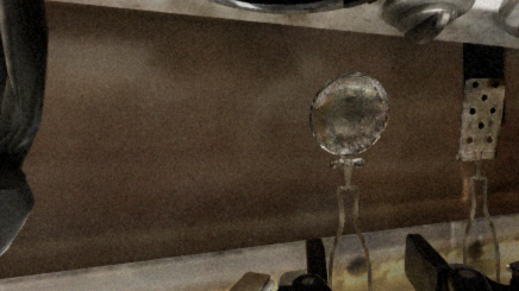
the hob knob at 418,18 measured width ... 2.2 cm
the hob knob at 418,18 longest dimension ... 3.5 cm
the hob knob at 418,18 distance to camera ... 20.1 cm
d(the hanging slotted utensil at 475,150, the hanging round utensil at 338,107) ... 10.0 cm
